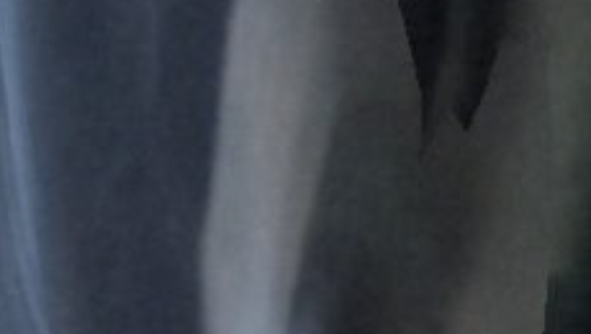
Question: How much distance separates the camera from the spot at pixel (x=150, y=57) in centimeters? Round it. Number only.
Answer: 16

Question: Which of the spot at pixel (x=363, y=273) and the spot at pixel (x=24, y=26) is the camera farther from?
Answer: spot at pixel (x=24, y=26)

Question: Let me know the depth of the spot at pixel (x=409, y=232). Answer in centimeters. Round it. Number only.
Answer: 11

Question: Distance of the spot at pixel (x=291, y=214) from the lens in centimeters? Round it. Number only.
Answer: 12

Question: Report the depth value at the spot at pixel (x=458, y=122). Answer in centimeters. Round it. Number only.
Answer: 11

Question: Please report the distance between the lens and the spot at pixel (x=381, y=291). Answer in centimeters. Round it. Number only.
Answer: 11

